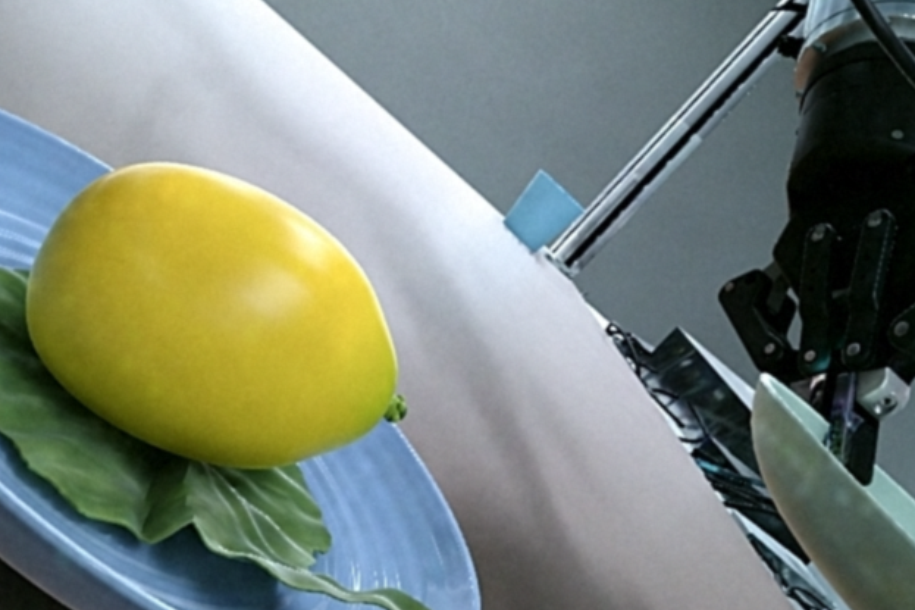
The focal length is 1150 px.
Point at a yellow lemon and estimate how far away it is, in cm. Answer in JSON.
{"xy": [149, 280], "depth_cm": 24.5}
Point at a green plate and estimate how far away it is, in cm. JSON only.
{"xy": [852, 529], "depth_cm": 28.3}
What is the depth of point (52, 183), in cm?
33.8
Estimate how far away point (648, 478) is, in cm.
79.6
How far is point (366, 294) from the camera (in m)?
0.275
